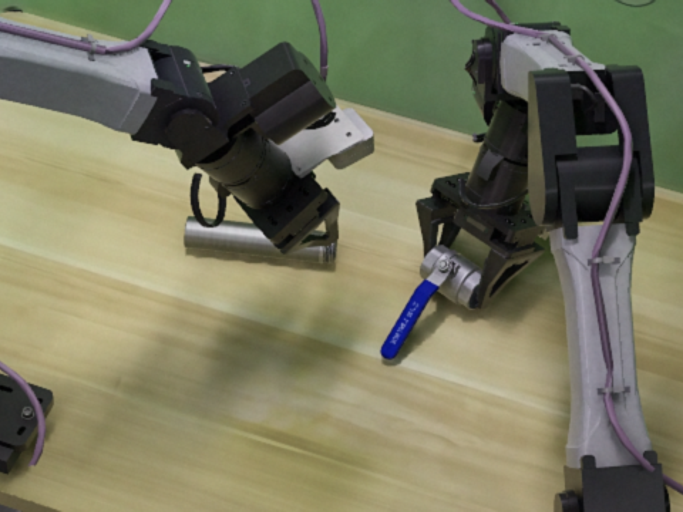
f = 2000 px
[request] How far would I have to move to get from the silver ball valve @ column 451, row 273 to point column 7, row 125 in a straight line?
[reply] 0.52 m.
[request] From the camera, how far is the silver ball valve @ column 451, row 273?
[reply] 1.92 m.
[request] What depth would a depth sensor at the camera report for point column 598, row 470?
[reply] 1.59 m.
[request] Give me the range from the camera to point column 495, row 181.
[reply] 1.88 m.
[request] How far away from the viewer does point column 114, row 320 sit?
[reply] 1.93 m.
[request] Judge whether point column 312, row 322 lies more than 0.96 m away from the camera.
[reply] Yep.
